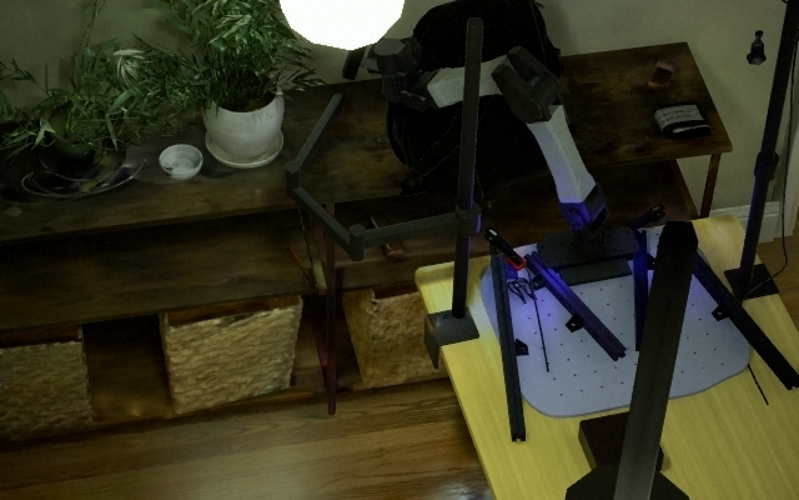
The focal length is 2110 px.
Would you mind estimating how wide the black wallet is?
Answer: 0.11 m.
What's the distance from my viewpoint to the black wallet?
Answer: 4.64 m.
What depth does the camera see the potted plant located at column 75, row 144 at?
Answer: 4.45 m.
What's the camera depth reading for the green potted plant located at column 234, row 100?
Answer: 4.47 m.
